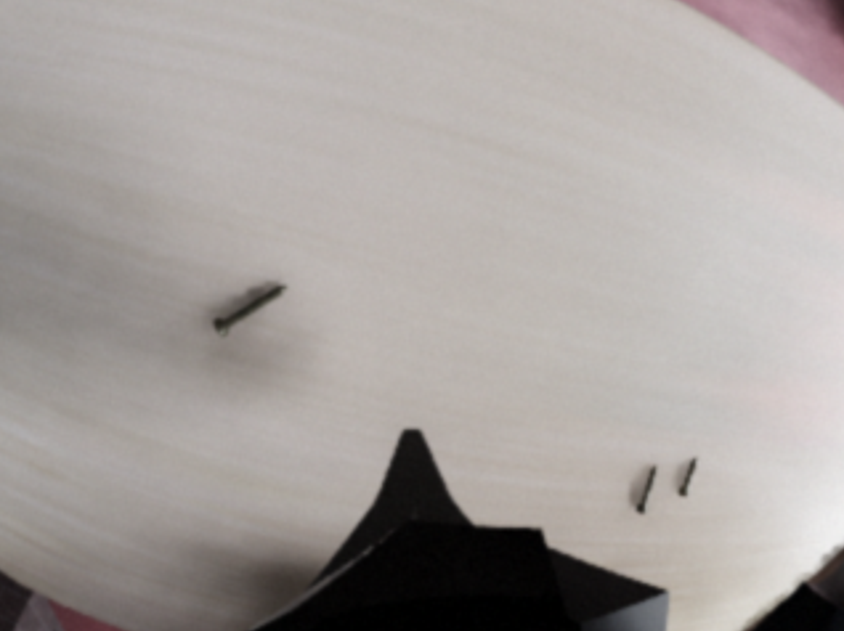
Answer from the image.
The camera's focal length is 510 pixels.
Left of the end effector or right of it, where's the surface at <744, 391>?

Right

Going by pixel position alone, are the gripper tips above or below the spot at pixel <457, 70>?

Below

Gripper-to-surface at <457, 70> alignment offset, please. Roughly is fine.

Right: 0 inches; up: 4 inches

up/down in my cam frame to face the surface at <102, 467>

Down

